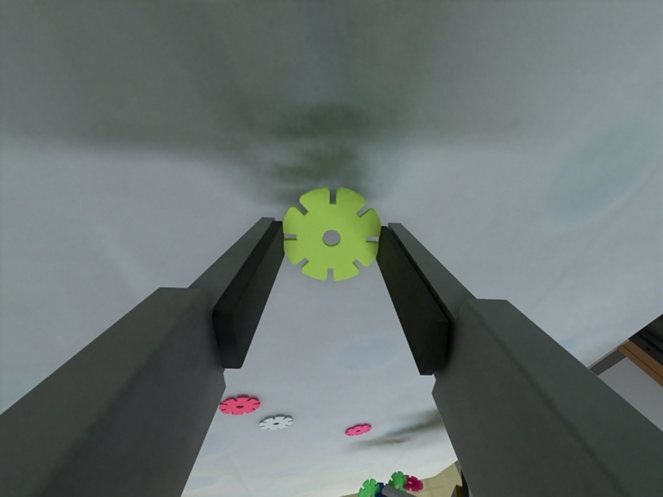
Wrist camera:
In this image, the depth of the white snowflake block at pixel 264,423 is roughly 9 in.
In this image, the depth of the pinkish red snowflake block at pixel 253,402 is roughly 8 in.
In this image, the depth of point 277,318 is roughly 6 in.
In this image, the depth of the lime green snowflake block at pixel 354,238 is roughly 3 in.
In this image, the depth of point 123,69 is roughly 3 in.
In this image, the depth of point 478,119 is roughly 4 in.
